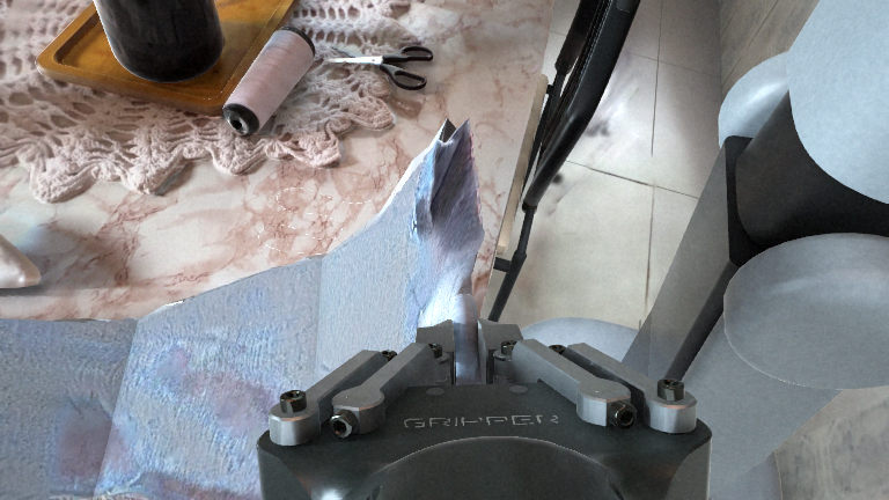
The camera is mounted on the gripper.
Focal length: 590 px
Please tell me the depth of the pale pink thread spool at x=254, y=89 as seen from the camera. (in mm)
Answer:
589
From the jaws, how far left or right is the pale pink thread spool at x=254, y=89 in mm? Positive means left.
Answer:
+198
Up or down relative to the camera picture to get the arm pointing at the pale pink thread spool at x=254, y=89?
Answer:
up
